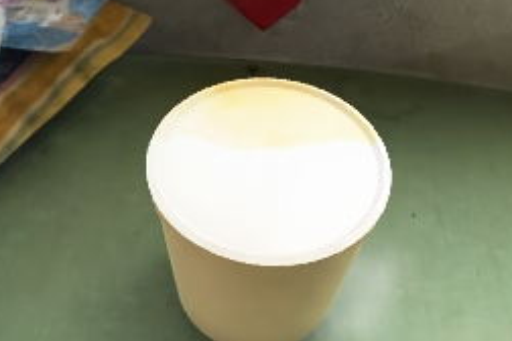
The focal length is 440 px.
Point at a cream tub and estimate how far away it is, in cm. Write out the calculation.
Pixel: (220, 179)
Endpoints: (164, 240), (389, 177)
Size in pixels = sqrt((389 - 164)^2 + (240 - 177)^2) = 234 px
Actual size ≈ 7.9 cm
Depth = focal length * actual size / size in pixels = 440 * 7.9 / 234 = 14.9 cm
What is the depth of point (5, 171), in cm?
26.0
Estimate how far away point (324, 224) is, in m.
0.133
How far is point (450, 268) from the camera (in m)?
0.225
